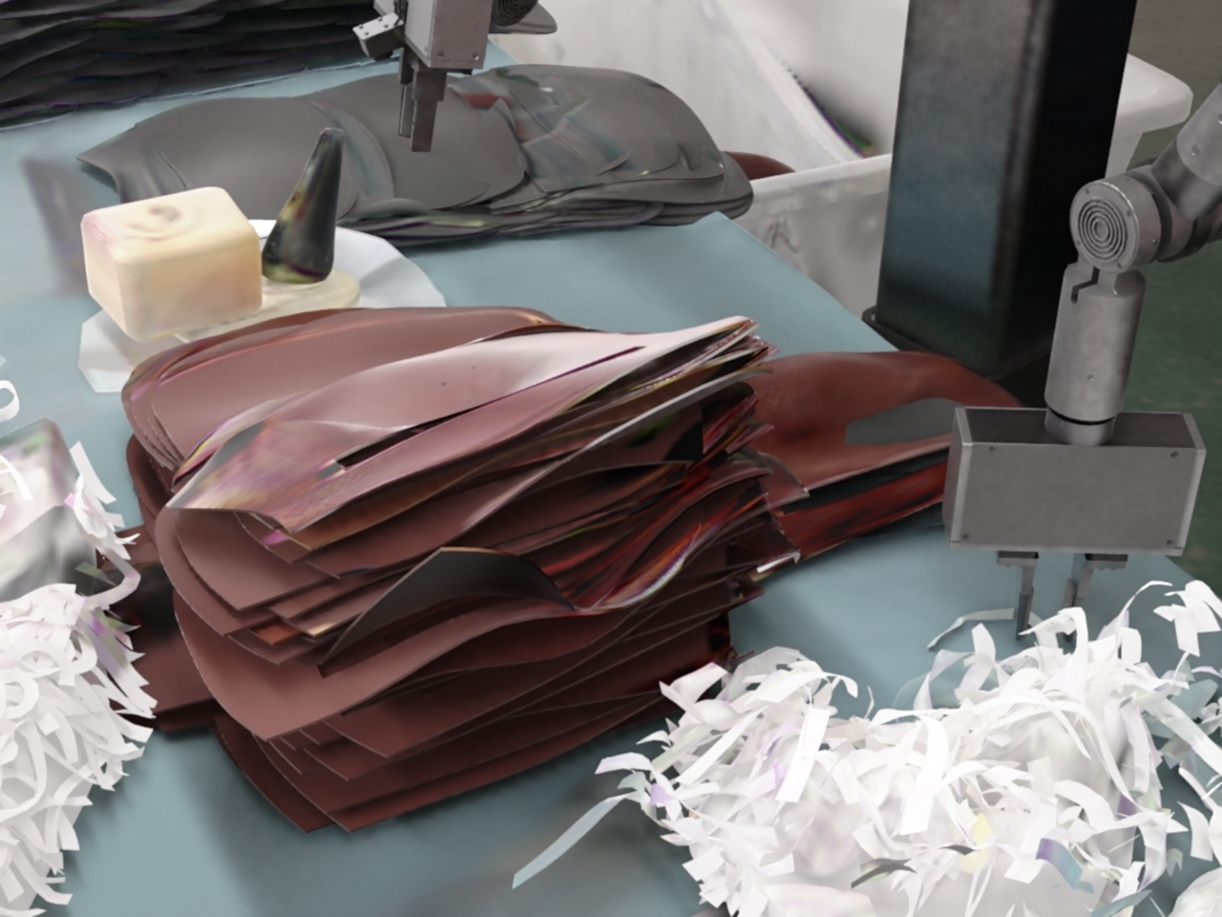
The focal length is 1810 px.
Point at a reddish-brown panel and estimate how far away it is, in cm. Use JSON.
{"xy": [282, 485], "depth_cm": 99.2}
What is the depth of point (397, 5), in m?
1.371
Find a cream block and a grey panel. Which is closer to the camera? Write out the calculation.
Cream block: at (169, 291), depth ≈ 149.3 cm
Grey panel: at (576, 156), depth ≈ 180.3 cm
Depths: 149.3 < 180.3
Closer to the camera: cream block
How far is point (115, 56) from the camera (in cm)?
201.2
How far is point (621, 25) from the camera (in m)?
2.565
